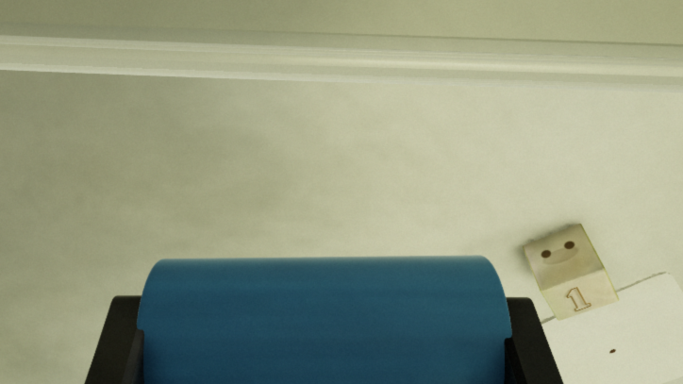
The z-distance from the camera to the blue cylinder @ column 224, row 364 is 86 millimeters.
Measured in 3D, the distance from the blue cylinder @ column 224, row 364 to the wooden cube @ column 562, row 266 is 225 millimeters.
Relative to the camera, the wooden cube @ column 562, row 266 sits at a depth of 273 millimeters.
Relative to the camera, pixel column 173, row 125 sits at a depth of 235 millimeters.
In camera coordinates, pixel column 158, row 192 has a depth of 260 millimeters.
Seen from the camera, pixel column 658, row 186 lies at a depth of 270 millimeters.
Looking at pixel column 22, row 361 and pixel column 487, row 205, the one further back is pixel column 22, row 361.
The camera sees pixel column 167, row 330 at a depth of 86 millimeters.
